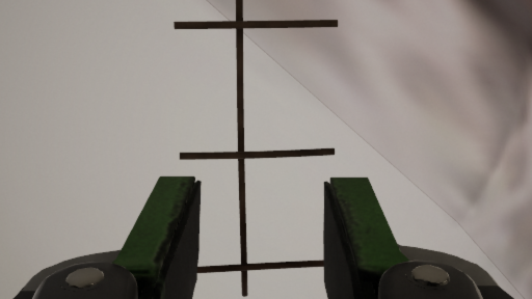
gripper-frame offset to pixel (241,79)? Left 1.0 centimeters, up 0.9 centimeters, forward 13.7 centimeters
How far must you still advance to be level with pixel (410,139)? 14.4 centimeters
How far ahead, along the approach direction, is pixel (331,136) from the gripper fingers? 14.3 centimeters
